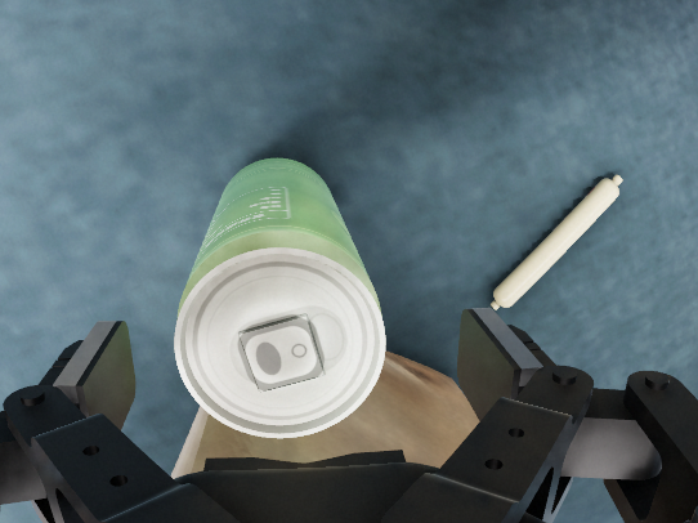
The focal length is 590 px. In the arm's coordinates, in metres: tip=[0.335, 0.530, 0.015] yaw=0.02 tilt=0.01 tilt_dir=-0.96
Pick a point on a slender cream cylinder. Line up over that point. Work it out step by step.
Slender cream cylinder: pixel (545, 250)
Spot straight below the gripper: (294, 336)
Error right in the image ≈ 0.130 m
Error up in the image ≈ -0.017 m (measured in the arm's xy plane; from this camera angle, the point appears above the landing spot)
Image right, in the arm's axes = (cos(yaw), sin(yaw)) = (cos(0.02), sin(0.02)) = (1.000, 0.020)
Image up, in the arm's axes = (-sin(yaw), cos(yaw)) = (-0.020, 1.000)
Move = error right × image right + error up × image up = 0.130 × (1.000, 0.020) + (-0.017) × (-0.020, 1.000) = (0.130, -0.014) m
New position = tip + move = (0.335, 0.530) + (0.130, -0.014) = (0.465, 0.516) m
Distance to move = √(0.130² + (-0.014)²) = 0.131 m
Lined up before moving (within 0.02 m)? 0.131 ≥ 0.02, so no
